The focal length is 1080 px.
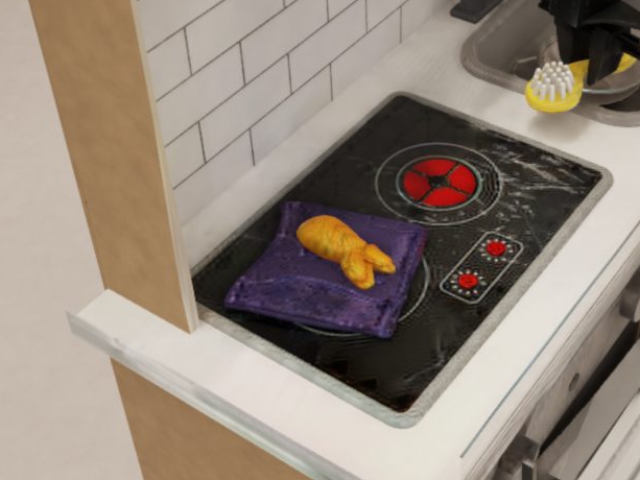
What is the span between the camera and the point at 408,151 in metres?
0.81

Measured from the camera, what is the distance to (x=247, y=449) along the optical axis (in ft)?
2.31

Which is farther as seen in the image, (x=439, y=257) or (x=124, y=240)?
(x=439, y=257)

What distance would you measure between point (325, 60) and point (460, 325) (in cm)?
25.9

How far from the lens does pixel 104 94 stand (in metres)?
0.59

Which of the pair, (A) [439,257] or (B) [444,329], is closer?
(B) [444,329]

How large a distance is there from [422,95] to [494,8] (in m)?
0.14

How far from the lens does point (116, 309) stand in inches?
27.96

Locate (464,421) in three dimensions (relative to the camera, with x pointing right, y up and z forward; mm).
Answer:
(84, -106, 632)

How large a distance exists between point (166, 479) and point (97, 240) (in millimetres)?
226

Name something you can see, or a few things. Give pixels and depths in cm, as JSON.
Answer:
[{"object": "yellow dish brush", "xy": [553, 86], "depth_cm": 77.8}, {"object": "purple folded cloth", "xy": [299, 298], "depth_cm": 69.1}, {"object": "orange toy", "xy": [326, 242], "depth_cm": 71.1}]

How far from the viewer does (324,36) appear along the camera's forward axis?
0.82 m

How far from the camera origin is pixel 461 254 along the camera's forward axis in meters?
0.73

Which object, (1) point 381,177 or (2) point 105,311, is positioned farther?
(1) point 381,177

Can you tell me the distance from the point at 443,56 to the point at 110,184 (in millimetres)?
366

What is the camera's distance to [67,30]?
0.57 m

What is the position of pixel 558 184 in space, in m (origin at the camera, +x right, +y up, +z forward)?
(0.170, 0.040, 0.773)

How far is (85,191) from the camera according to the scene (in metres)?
0.67
